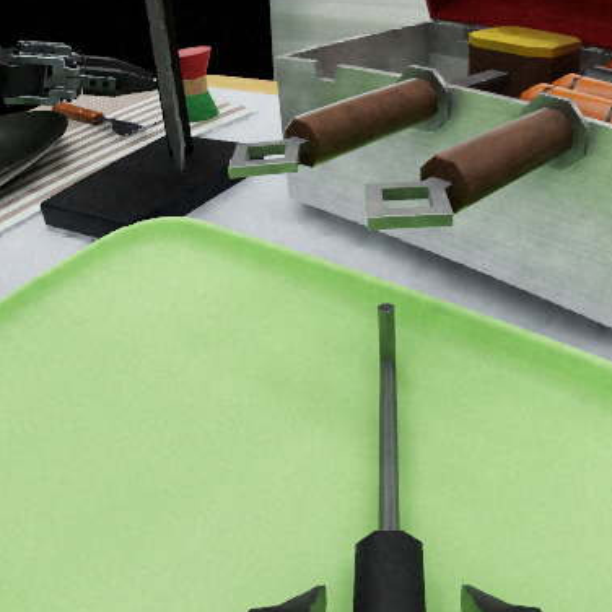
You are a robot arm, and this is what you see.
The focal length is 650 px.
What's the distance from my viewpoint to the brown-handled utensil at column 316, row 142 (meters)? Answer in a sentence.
The brown-handled utensil at column 316, row 142 appears at a camera distance of 0.221 metres.

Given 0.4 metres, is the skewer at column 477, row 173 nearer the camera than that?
Yes.

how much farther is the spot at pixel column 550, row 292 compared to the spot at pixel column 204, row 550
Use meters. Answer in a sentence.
Relative to the spot at pixel column 204, row 550, the spot at pixel column 550, row 292 is further back by 0.079 metres.

